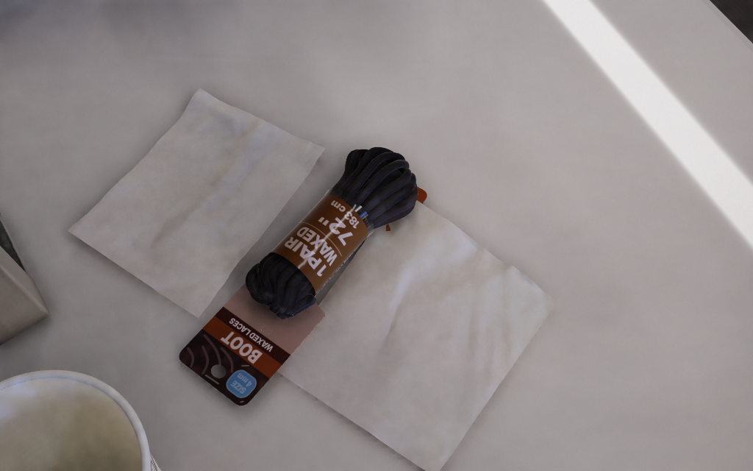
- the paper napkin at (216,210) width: 11cm.
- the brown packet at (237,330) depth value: 47cm.
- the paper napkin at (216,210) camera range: 51cm.
